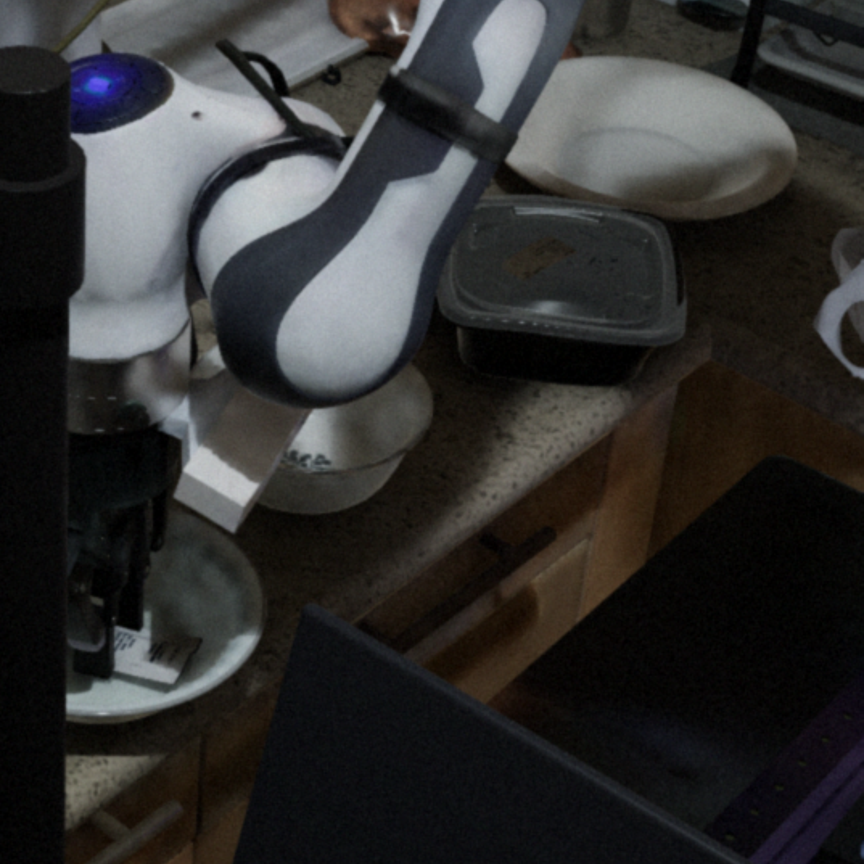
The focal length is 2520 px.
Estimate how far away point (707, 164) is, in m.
1.872
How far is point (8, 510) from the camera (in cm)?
95.3
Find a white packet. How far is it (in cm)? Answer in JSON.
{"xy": [171, 649], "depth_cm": 139.7}
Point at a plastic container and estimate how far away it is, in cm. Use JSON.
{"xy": [546, 351], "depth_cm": 162.2}
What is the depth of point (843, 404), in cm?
166.9
